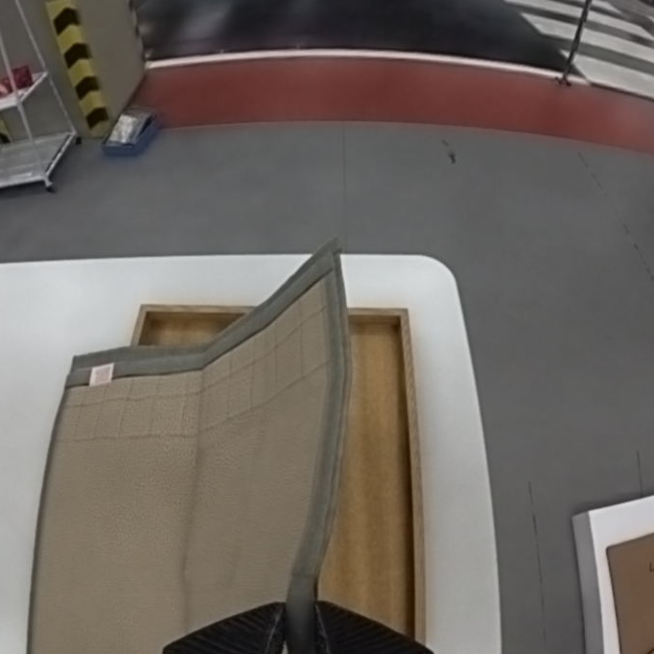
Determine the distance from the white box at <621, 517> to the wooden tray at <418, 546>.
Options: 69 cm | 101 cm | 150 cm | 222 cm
101 cm
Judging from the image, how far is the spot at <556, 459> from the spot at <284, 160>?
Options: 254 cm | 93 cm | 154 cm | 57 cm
154 cm
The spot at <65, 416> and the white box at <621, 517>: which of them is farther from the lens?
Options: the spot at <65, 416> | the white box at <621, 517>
the white box at <621, 517>
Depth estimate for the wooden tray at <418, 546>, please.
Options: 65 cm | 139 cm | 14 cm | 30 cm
30 cm
